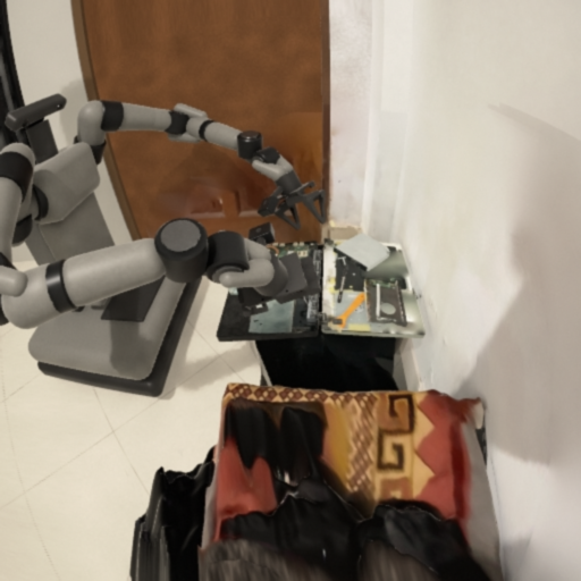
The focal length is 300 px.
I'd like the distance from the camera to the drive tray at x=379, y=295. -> Approx. 27.3 inches.
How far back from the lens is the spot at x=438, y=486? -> Approx. 12.7 inches.
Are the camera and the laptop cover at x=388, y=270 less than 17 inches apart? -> No.
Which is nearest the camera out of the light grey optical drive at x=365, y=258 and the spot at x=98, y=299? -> The spot at x=98, y=299.
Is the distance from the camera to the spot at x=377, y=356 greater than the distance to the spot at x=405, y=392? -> Yes.
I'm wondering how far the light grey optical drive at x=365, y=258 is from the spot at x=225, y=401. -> Approx. 21.8 inches.
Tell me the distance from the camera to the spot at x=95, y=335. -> Approx. 26.9 inches.
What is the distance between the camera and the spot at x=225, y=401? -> Approx. 16.6 inches.
